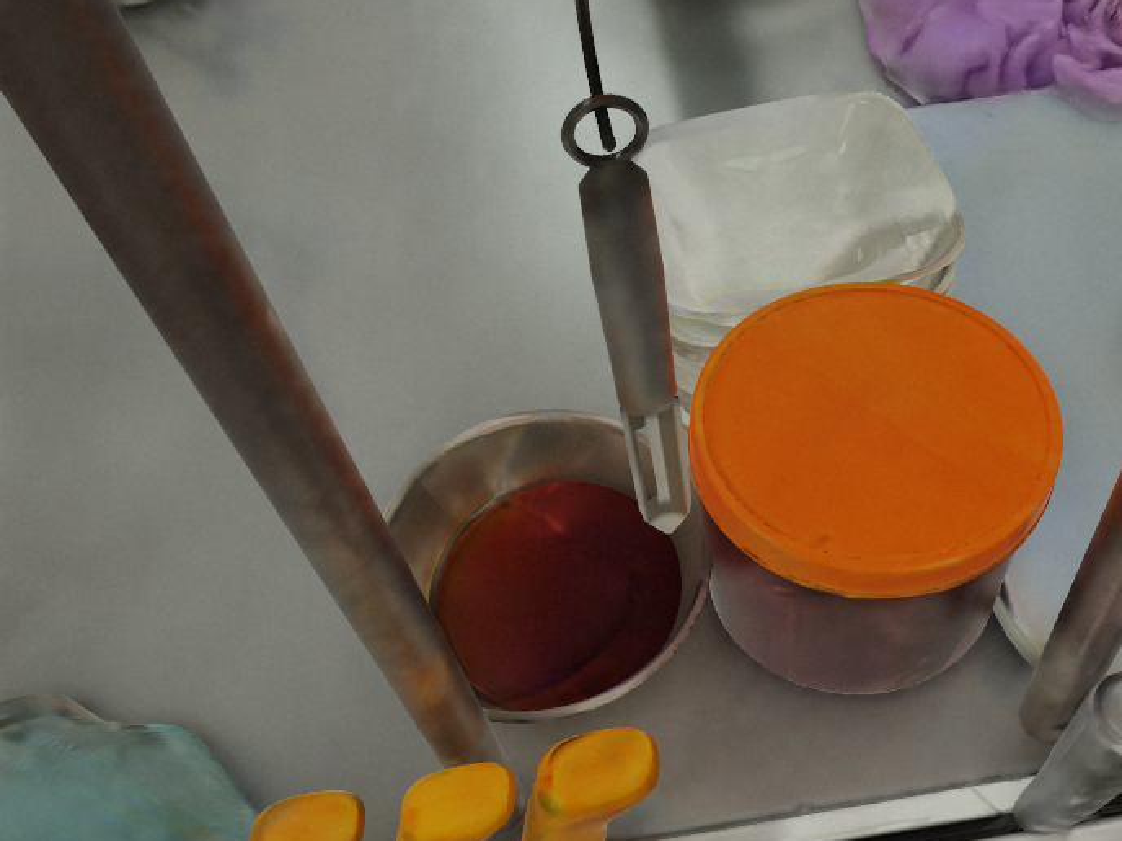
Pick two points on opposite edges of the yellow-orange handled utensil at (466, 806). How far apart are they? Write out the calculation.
Physical span ≈ 4.1 cm
Opposite edges: (401, 806), (514, 806)
Apparent span = 514 - 401 = 113 px
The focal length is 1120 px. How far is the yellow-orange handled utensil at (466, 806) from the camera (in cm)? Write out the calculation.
Depth = focal length × physical span / apparent span = 1120 × 4.1 / 113 = 40.6 cm
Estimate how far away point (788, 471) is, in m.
0.427
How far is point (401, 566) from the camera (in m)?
0.340
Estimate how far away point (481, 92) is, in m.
0.836
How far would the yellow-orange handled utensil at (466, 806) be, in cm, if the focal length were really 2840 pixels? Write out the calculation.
Depth = focal length × physical span / apparent span = 2840 × 4.1 / 113 = 103.0 cm
